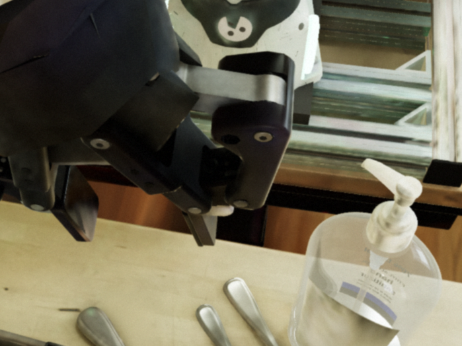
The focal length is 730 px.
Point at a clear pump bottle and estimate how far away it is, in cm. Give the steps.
Location: (379, 300)
Opposite edges: (302, 273), (418, 329)
Size in pixels = √((418 - 302)² + (329 - 273)²) = 129 px
Real size ≈ 9.6 cm
Depth = focal length · real size / size in pixels = 730 · 9.6 / 129 = 54.3 cm
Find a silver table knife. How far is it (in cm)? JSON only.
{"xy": [105, 333], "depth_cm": 67.2}
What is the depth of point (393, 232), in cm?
47.2
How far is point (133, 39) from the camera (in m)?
0.177
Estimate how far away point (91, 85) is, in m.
0.173
